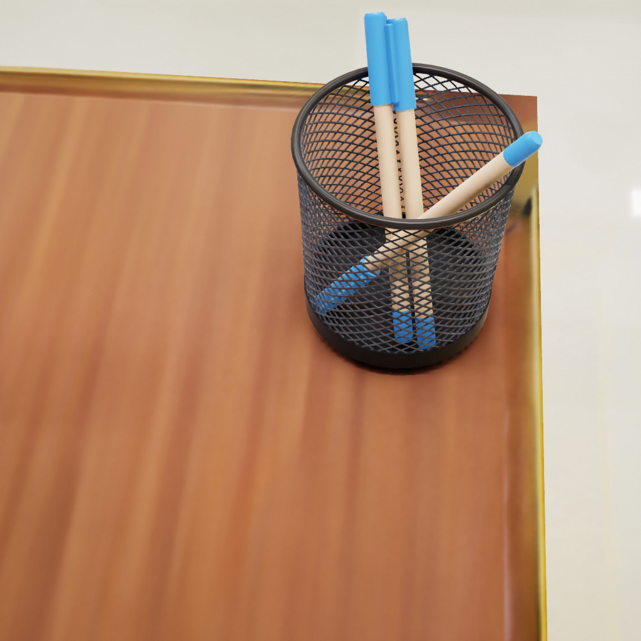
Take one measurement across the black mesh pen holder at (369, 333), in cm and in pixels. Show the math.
Real span ≈ 8.4 cm
Opposite edges: (299, 198), (500, 248)
Span in the image = √((500 - 299)² + (248 - 198)²) = 207 px
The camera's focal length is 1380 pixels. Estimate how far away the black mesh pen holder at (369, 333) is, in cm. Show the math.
Distance = focal length × real span / span in the image = 1380 × 8.4 / 207 = 56.0 cm
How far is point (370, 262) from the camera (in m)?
0.54
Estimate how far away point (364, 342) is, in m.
0.58
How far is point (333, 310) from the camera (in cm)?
57.7
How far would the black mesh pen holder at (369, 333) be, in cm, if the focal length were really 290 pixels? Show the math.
Distance = focal length × real span / span in the image = 290 × 8.4 / 207 = 11.8 cm
